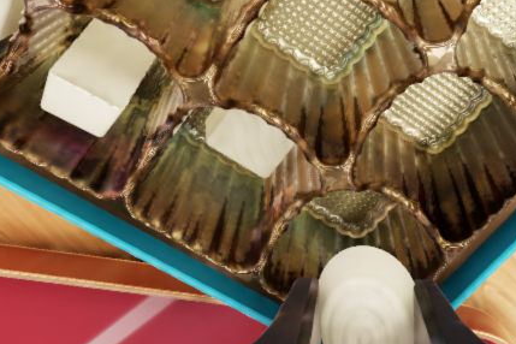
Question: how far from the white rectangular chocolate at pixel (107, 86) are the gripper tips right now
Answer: 0.098 metres

